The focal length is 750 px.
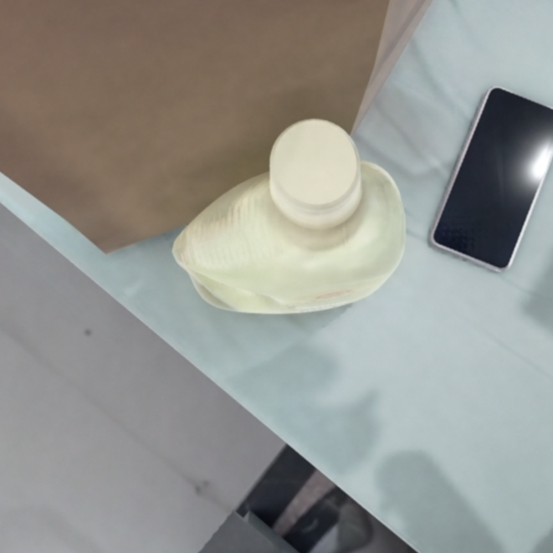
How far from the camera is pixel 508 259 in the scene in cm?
69.1

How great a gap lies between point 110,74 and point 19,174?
0.116 meters

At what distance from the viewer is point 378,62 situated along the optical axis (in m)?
0.495

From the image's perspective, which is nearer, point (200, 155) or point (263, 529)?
point (200, 155)

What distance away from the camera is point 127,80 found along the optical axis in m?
0.373

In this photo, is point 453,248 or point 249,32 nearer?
point 249,32

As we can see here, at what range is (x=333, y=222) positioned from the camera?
46.7cm

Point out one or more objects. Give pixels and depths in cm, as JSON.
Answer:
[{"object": "yellow plastic jug", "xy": [326, 269], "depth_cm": 48.7}, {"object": "phone", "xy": [486, 172], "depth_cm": 70.1}]

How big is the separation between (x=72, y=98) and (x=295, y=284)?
19.4cm

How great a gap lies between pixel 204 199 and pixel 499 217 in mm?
274

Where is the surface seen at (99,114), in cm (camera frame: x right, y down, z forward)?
(-9.4, -8.6, 40.0)

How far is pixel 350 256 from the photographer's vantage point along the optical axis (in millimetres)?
483

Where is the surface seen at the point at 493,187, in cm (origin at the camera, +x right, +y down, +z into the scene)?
(20.1, -8.2, 70.0)

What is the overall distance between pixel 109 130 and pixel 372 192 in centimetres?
16.8

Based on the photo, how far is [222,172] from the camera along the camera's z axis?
575 mm

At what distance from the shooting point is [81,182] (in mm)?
492

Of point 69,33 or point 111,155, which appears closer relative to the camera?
point 69,33

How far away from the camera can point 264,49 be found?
385 mm
